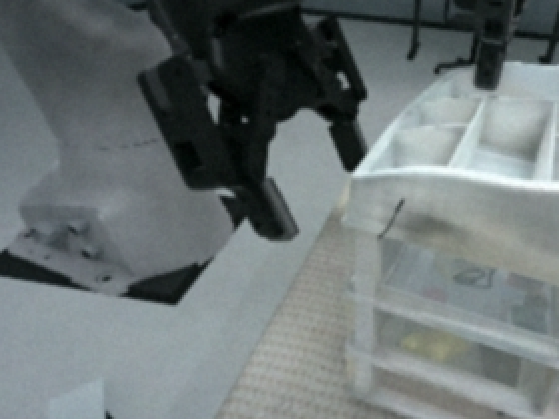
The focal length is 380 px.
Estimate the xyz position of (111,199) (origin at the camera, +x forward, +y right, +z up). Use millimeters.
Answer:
(415, -133, 8)

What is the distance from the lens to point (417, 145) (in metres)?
0.225

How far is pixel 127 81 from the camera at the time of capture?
0.366 m

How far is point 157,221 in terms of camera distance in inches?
17.00

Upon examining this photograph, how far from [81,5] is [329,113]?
19.4cm

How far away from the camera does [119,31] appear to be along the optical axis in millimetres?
354

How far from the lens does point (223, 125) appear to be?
231 millimetres

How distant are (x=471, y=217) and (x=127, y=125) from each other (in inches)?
12.16

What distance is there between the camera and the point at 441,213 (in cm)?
16.9

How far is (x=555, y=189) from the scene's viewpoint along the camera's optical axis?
13.1 centimetres

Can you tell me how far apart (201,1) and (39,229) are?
330 millimetres

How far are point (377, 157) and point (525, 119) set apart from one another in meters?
0.117

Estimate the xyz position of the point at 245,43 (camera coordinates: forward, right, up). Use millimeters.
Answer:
(215, -10, 85)

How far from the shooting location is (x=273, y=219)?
0.737 ft

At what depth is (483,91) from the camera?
0.307 m

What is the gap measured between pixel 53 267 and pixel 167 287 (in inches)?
4.78

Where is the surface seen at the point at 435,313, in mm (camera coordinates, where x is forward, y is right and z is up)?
(215, 98, -64)
